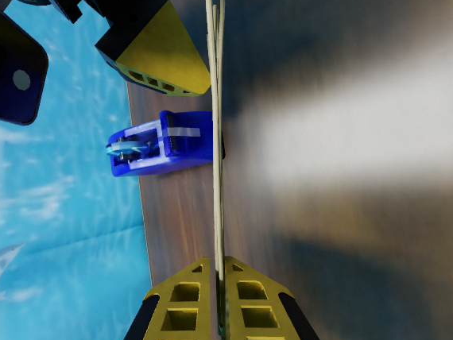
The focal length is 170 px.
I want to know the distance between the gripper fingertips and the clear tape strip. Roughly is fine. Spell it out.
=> eleven centimetres
